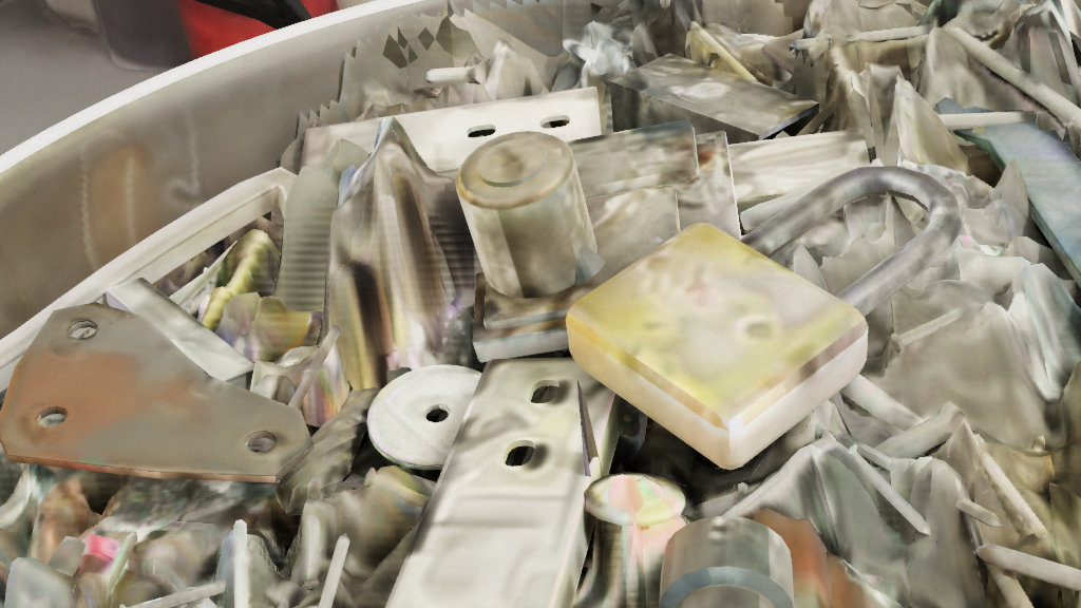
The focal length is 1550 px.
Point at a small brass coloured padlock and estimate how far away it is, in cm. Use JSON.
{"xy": [700, 338], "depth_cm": 19.8}
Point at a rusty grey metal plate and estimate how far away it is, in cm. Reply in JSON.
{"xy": [168, 415], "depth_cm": 21.8}
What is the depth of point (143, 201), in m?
0.28
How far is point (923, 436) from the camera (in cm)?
20.8
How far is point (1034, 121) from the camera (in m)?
0.25
